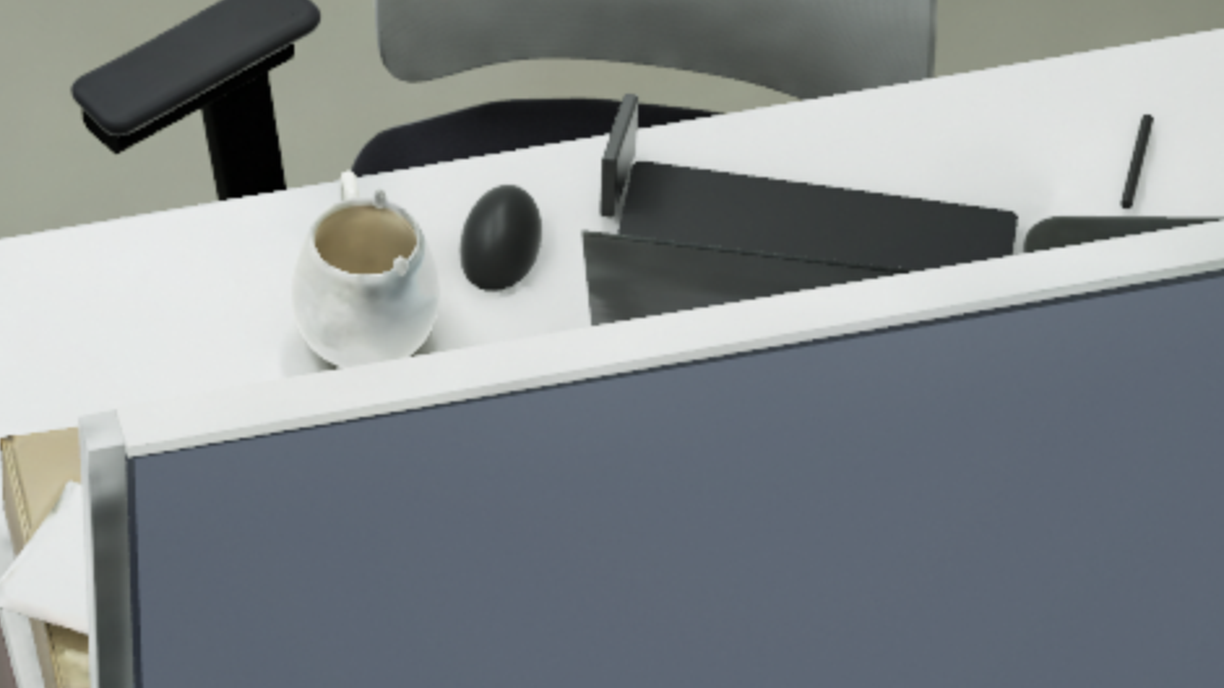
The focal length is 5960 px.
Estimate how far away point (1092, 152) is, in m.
4.71
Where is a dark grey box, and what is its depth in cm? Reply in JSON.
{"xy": [621, 165], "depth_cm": 461.2}
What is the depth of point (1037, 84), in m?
4.76
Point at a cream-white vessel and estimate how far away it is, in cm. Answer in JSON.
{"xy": [386, 293], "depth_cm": 443.2}
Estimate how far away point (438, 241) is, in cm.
460.2
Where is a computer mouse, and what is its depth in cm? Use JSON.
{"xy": [511, 220], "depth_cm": 456.4}
